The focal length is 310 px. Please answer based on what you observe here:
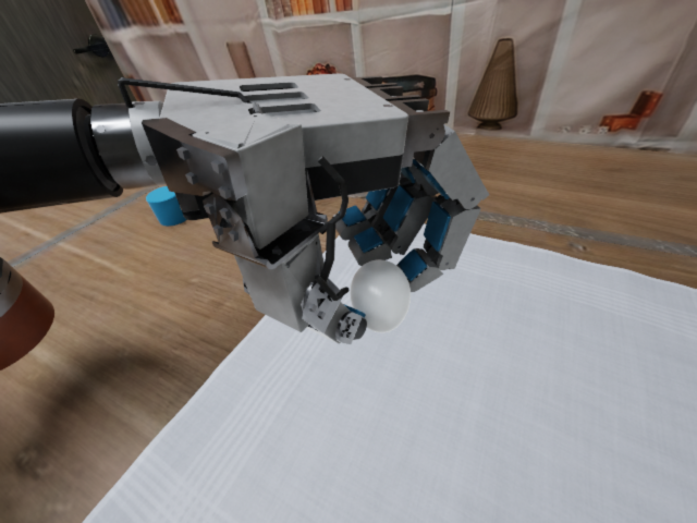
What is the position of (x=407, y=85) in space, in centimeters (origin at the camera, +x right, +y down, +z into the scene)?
(10.9, -32.2, 56.8)

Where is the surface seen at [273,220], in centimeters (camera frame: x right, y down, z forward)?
(-2.9, -1.6, 11.9)

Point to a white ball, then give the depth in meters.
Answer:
[390,306], 0.214 meters

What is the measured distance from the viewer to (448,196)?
0.201 meters

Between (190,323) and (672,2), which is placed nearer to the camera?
(190,323)

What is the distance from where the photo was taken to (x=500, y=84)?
20.07 inches

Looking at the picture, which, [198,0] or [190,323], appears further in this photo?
[198,0]

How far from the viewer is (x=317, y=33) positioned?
1.879 ft

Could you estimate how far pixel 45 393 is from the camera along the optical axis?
9.94 inches

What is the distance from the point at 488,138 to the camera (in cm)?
56.0

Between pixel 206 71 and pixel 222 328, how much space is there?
2.329ft

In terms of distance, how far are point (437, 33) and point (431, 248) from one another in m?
0.441

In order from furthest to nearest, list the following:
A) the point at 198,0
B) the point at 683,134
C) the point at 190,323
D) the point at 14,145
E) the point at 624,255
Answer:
the point at 198,0 > the point at 683,134 > the point at 624,255 > the point at 190,323 > the point at 14,145

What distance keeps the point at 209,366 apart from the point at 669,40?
2.217 feet

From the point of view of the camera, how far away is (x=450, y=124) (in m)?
0.588

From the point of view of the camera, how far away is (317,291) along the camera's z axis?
0.140 m

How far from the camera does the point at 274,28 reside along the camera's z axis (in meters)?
0.599

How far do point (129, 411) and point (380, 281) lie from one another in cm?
21.5
